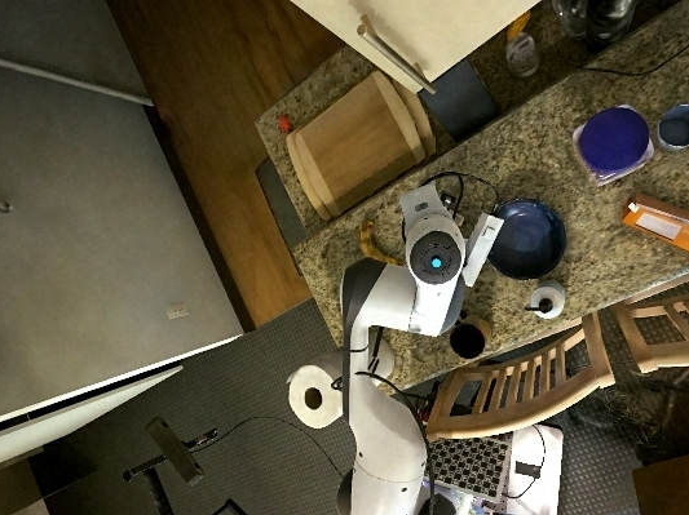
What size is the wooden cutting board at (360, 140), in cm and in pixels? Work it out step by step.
True size ≈ 36.9 cm
Edges: (308, 176), (409, 109)
Size in pixels = sqrt((409 - 308)^2 + (176 - 109)^2) = 121 px
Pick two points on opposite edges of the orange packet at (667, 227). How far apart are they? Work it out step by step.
True size ≈ 7.2 cm
Edges: (662, 239), (677, 206)
Size in pixels = sqrt((677 - 662)^2 + (239 - 206)^2) = 36 px
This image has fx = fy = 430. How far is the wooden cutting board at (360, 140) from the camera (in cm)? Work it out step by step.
Distance from the camera = focal length * true size / size in pixels = 430 * 36.9 / 121 = 131.1 cm
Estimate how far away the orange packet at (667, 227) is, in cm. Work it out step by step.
Distance from the camera = focal length * true size / size in pixels = 430 * 7.2 / 36 = 86.0 cm
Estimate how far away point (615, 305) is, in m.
1.190
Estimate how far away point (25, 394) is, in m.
1.532
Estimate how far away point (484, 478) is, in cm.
115.4
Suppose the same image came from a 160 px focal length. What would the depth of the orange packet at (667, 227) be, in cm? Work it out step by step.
Distance from the camera = focal length * true size / size in pixels = 160 * 7.2 / 36 = 32.0 cm
